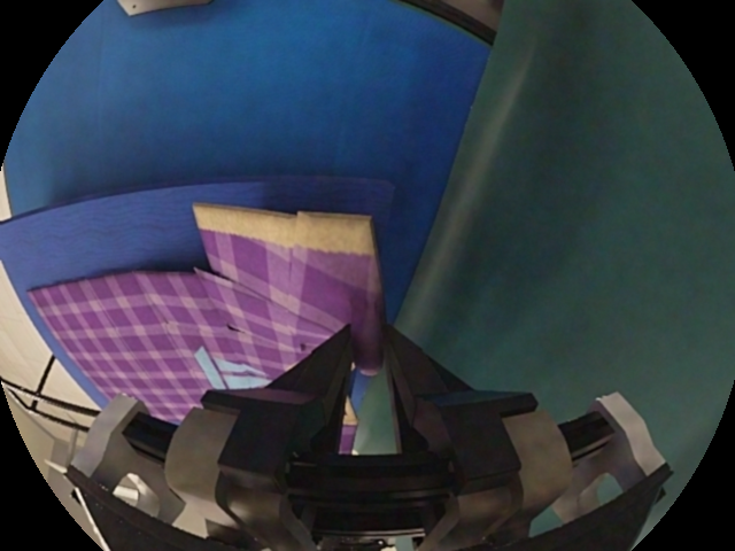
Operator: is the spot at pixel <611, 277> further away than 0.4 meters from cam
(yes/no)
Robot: No.
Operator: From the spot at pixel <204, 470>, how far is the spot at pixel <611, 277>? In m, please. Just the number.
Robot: 0.281
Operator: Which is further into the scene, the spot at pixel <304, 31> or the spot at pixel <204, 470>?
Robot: spot at pixel <304, 31>
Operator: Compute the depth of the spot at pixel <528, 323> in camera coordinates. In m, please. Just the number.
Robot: 0.254
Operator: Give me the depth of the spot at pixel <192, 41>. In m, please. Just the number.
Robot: 0.142
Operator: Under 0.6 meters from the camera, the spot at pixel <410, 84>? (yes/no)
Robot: Yes.
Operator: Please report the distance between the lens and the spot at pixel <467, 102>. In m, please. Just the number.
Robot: 0.261
